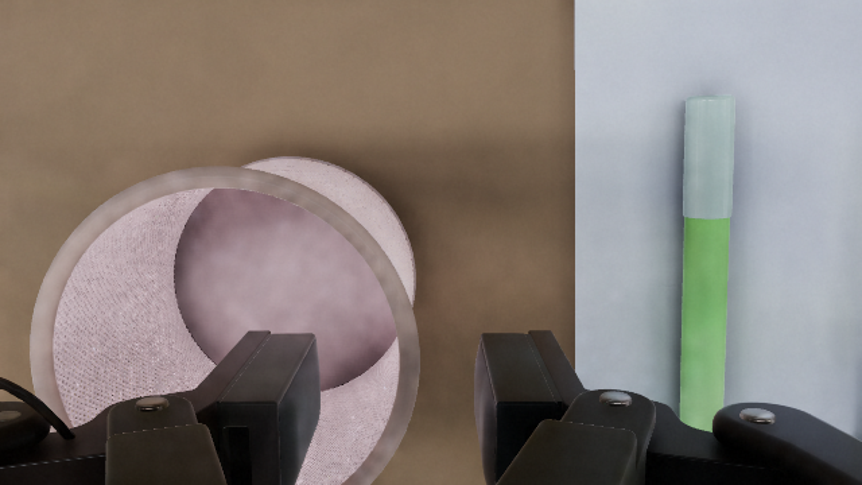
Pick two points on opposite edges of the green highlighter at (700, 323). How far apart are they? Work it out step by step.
Actual span ≈ 1.4 cm
Endpoints: (681, 323), (725, 324)
Apparent span = √((725 − 681)² + (324 − 323)²) = 44 px
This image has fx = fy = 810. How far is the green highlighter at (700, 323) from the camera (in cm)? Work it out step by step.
Distance = focal length × actual span / apparent span = 810 × 1.4 / 44 = 25.8 cm
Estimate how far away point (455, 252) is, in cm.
27.8
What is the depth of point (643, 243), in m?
0.28
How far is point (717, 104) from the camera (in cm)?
25.3
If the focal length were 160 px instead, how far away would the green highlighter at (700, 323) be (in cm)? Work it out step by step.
Distance = focal length × actual span / apparent span = 160 × 1.4 / 44 = 5.1 cm
